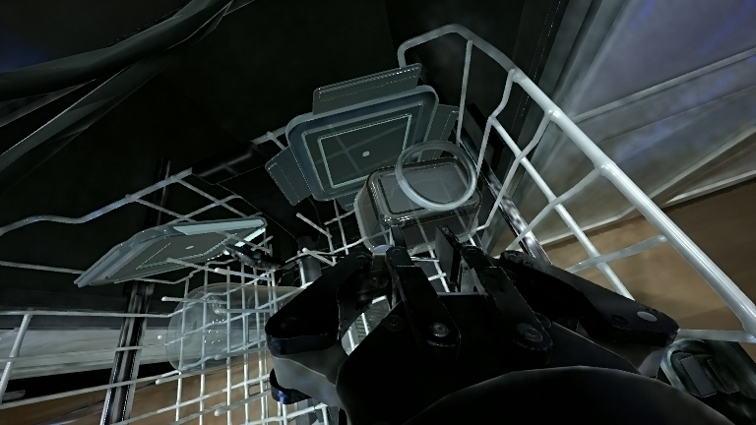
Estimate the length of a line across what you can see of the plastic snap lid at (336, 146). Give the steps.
Physical size ≈ 17.2 cm
Opposite edges: (279, 188), (423, 84)
Size in the image = sqrt((423 - 279)^2 + (188 - 84)^2) = 178 px
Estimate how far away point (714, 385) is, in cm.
10.6
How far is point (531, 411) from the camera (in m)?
0.033
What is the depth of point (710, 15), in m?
0.163
